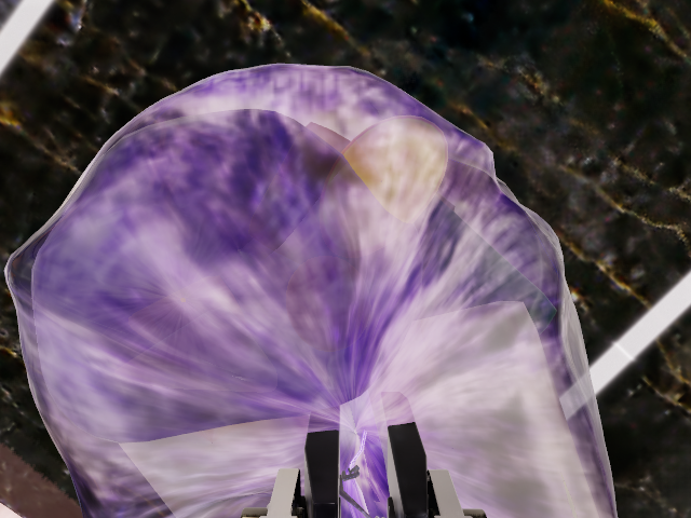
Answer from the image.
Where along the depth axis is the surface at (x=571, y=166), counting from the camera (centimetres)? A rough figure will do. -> 25cm
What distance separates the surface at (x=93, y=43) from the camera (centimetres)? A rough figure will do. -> 24cm
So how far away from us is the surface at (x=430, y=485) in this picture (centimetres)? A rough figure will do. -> 9cm
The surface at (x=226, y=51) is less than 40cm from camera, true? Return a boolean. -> True
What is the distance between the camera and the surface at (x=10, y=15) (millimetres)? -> 235mm
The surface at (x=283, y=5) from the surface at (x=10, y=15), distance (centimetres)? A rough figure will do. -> 16cm
